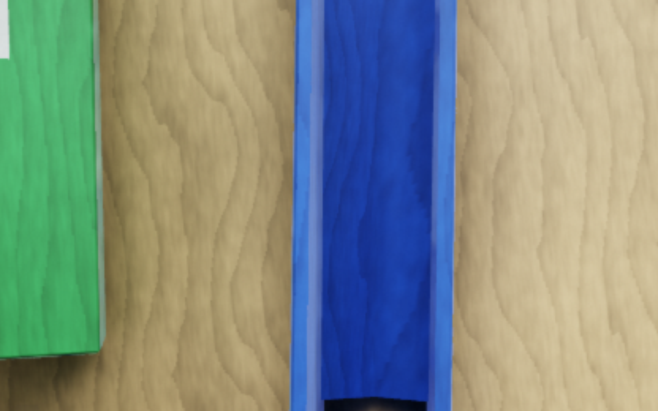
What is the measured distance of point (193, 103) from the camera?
173 millimetres

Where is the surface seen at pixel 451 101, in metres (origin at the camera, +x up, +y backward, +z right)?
(0.018, -0.134, 0.021)

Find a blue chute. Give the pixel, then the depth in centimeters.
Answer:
(370,56), 16.1 centimeters

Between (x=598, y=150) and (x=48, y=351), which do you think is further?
(x=598, y=150)

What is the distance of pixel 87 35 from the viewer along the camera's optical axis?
0.147 m

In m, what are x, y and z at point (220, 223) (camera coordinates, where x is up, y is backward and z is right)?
(-0.004, -0.171, -0.023)

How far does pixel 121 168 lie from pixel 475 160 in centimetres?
7.6

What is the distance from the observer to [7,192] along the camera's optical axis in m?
0.142

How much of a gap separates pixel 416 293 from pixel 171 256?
5.4cm

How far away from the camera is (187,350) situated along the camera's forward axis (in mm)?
170

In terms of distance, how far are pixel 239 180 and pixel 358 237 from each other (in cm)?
3.0

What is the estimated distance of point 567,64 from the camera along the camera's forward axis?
0.166 metres

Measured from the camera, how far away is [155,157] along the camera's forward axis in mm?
173

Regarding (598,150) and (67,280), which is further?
(598,150)

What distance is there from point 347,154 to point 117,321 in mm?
62

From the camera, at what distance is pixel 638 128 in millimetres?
164

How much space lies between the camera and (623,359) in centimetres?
16.1
